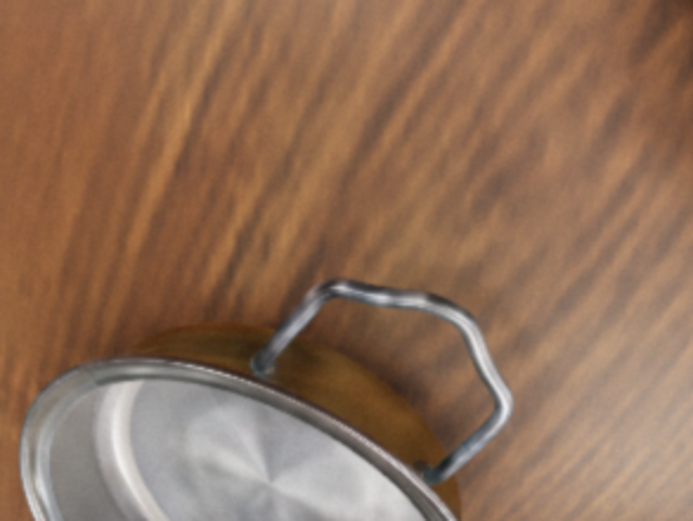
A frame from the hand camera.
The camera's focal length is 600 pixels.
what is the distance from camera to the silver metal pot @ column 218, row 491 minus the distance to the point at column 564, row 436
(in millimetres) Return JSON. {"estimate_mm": 25}
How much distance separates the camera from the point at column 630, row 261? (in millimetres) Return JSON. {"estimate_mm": 100}
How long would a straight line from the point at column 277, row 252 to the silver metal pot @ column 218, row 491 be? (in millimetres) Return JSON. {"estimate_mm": 67}
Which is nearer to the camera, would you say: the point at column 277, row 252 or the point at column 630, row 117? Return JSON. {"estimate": "point at column 630, row 117"}
